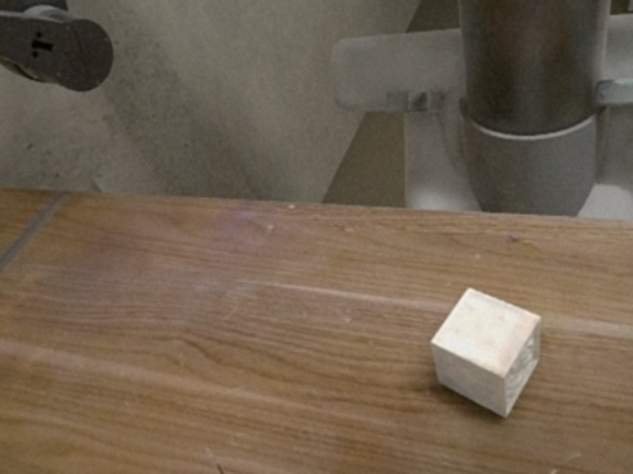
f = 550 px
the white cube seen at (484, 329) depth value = 36 centimeters
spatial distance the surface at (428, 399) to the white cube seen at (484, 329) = 7 centimeters
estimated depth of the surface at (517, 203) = 71 centimeters
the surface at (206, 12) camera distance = 129 centimeters
